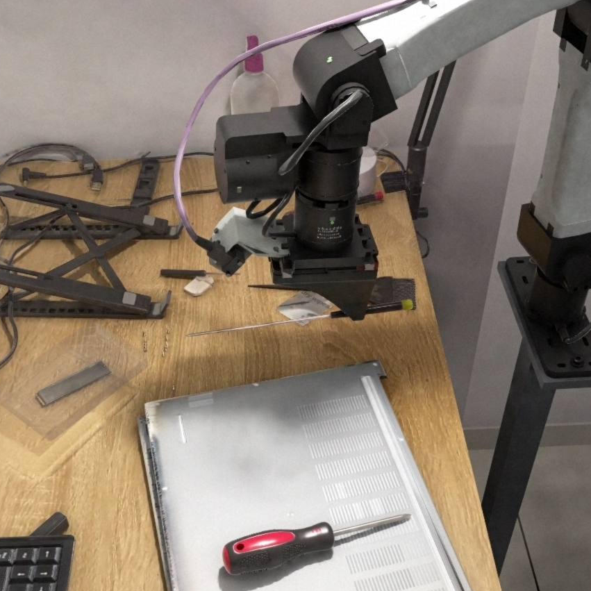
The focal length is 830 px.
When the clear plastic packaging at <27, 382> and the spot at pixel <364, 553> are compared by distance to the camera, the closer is the spot at pixel <364, 553>.
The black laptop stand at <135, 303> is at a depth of 973 mm.
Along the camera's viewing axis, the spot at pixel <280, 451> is 801 mm out.
